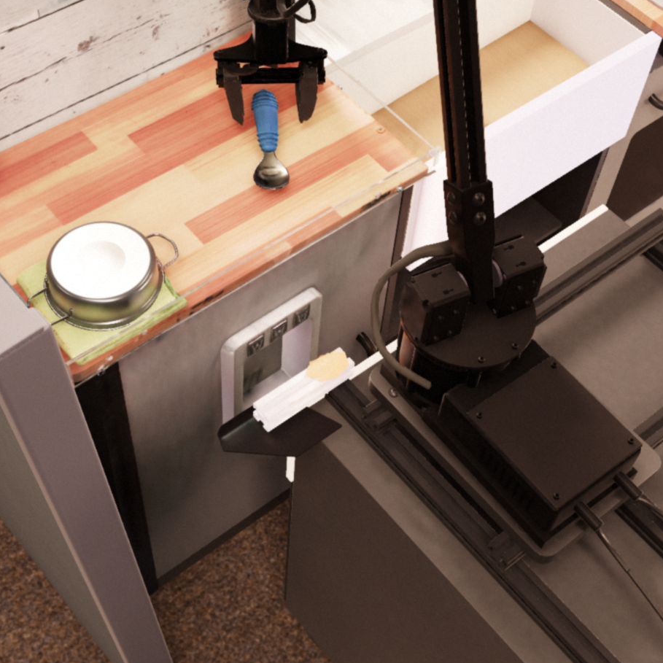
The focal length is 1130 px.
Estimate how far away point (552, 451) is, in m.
0.790
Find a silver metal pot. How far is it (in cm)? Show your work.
Pixel: (130, 277)
Edge pixels: (48, 253), (154, 301)
Size in pixels = sqrt((154 - 48)^2 + (301 - 253)^2) = 116 px
Actual size: about 9.2 cm
Depth = focal length * actual size / size in pixels = 1130 * 9.2 / 116 = 89.6 cm
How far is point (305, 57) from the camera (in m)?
0.991
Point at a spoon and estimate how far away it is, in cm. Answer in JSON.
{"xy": [267, 130], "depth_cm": 103.0}
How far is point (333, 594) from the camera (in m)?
1.101
